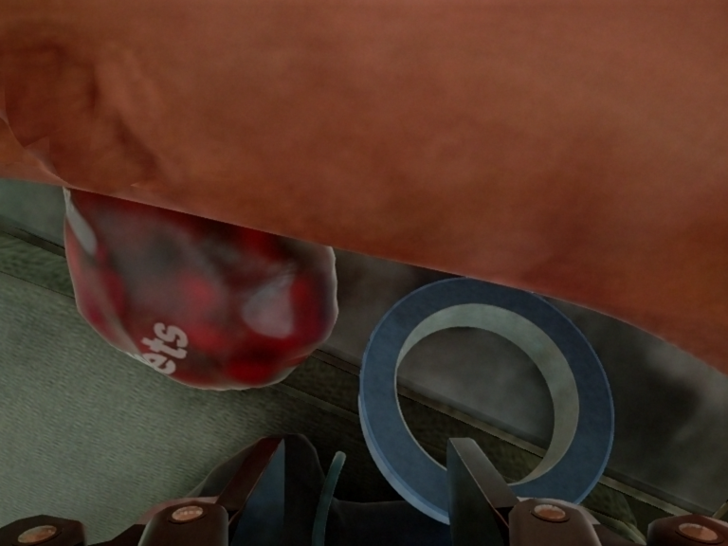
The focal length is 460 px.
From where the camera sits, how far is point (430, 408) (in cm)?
27.4

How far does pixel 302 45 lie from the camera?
0.07m

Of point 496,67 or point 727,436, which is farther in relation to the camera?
point 727,436

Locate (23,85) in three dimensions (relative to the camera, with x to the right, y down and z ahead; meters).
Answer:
(-0.062, -0.034, 0.083)

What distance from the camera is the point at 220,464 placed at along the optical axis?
0.23 m

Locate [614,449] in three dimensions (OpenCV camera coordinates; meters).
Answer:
(0.143, 0.101, 0.262)

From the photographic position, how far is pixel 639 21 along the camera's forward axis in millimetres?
73

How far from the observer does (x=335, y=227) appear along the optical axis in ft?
0.35

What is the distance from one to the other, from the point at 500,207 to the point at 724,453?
25.8 cm

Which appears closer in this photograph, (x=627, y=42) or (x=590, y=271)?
(x=627, y=42)

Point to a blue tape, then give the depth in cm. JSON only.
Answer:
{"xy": [483, 301], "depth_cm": 21.3}

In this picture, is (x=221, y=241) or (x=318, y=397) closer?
(x=221, y=241)

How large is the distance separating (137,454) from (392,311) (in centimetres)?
17.7

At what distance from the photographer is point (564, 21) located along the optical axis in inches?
2.86

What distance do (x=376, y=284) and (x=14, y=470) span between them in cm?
24.2

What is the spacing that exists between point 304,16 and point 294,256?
0.11 metres

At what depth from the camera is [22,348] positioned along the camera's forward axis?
0.834 ft

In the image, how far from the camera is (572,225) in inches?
3.93
